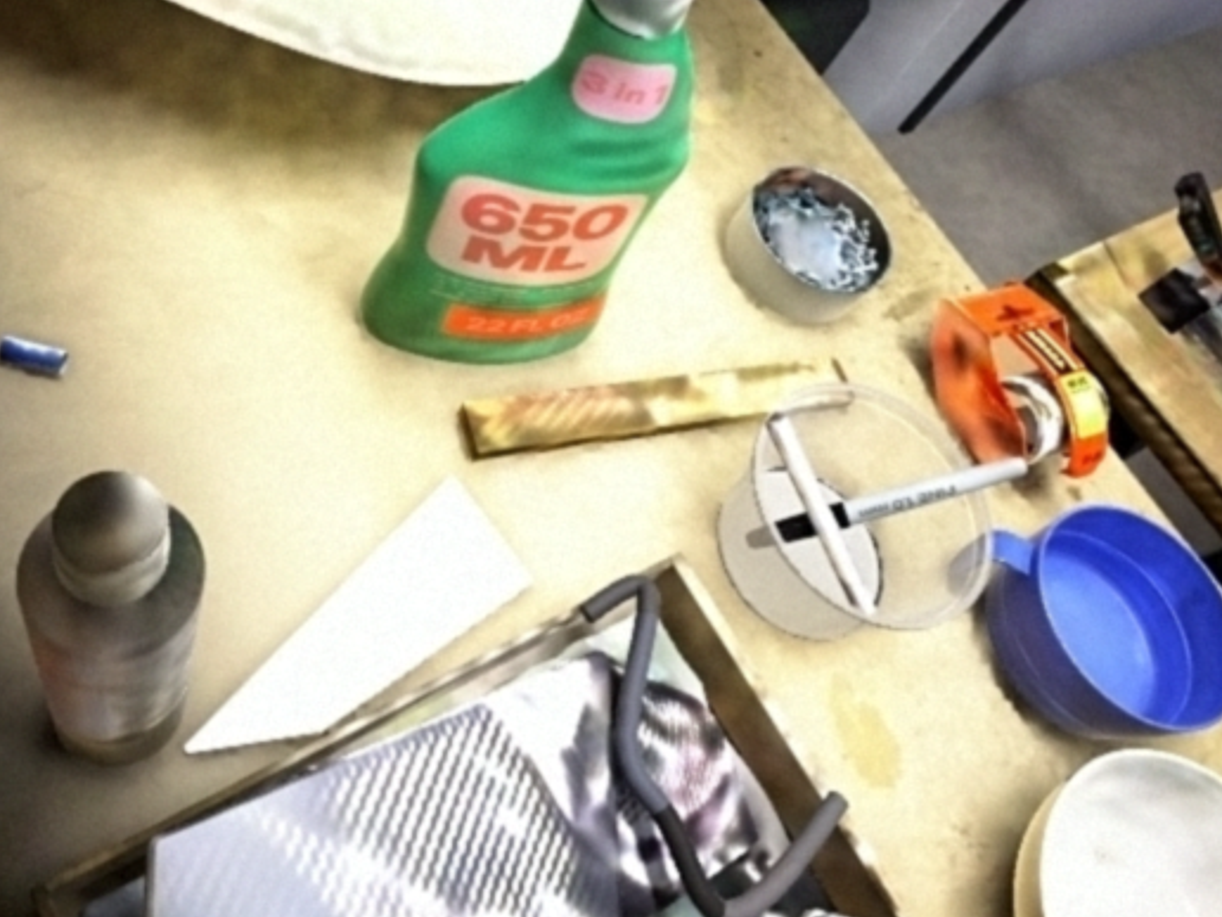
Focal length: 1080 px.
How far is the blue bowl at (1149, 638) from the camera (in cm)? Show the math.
Real size ~ 11.1 cm
Edge pixels: (1111, 504), (1111, 739)
Apparent size = 739 - 504 = 235 px
Distance = focal length * real size / apparent size = 1080 * 11.1 / 235 = 51.0 cm
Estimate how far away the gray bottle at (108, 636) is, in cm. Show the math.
Real size ~ 4.3 cm
Edge pixels: (31, 642), (196, 631)
Apparent size = sqrt((196 - 31)**2 + (642 - 631)**2) = 165 px
Distance = focal length * real size / apparent size = 1080 * 4.3 / 165 = 28.1 cm
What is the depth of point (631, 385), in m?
0.526
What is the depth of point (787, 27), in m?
1.838
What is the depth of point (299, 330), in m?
0.503
